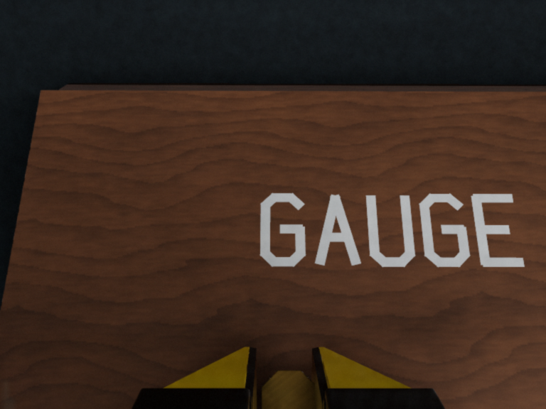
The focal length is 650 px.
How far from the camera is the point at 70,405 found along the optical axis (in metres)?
0.165

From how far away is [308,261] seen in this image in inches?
7.16

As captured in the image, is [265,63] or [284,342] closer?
[284,342]

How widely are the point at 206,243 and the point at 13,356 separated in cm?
5.9

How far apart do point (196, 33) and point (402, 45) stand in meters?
0.073

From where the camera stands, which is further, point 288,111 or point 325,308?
point 288,111

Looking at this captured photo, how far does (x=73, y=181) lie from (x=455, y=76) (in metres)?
0.138

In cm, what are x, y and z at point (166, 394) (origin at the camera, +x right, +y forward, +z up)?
(-2.0, 12.1, -3.6)

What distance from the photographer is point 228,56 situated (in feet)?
0.761

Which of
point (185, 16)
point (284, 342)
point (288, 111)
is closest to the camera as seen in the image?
point (284, 342)

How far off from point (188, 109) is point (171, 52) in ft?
0.127

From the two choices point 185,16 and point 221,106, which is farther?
point 185,16

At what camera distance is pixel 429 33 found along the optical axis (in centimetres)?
22.9

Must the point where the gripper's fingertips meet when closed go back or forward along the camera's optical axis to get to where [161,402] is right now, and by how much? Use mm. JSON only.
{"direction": "back", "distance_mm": 47}

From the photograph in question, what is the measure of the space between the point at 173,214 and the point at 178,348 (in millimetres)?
39

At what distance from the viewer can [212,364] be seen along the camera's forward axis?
14.3 centimetres

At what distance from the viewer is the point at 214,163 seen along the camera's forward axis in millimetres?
195

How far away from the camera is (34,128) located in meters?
0.200

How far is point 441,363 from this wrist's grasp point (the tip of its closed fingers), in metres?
0.041

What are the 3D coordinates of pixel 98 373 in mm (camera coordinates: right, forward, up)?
(-46, 169, -44)

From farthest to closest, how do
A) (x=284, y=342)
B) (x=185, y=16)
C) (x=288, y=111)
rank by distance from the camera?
1. (x=185, y=16)
2. (x=288, y=111)
3. (x=284, y=342)

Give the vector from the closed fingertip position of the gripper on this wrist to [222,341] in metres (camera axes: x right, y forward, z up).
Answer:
(-0.017, 0.007, 0.004)

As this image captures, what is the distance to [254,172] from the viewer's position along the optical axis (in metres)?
0.194

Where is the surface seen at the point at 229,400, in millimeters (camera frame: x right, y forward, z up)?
(-8, 119, -36)

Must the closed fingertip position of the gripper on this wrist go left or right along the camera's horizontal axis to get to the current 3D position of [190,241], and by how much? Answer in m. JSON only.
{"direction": "left", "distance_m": 0.027}

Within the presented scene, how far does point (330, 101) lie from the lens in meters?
0.205

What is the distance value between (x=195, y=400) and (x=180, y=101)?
110 mm
